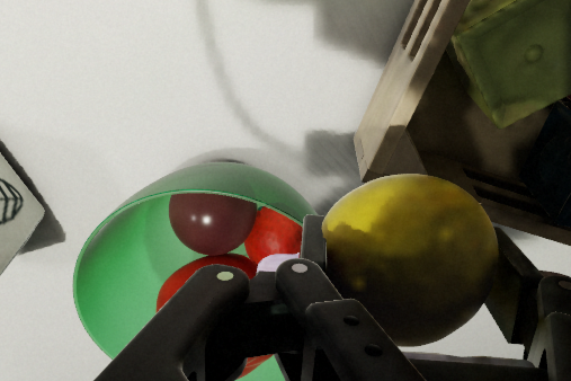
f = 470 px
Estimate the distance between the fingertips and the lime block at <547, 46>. 0.120 m
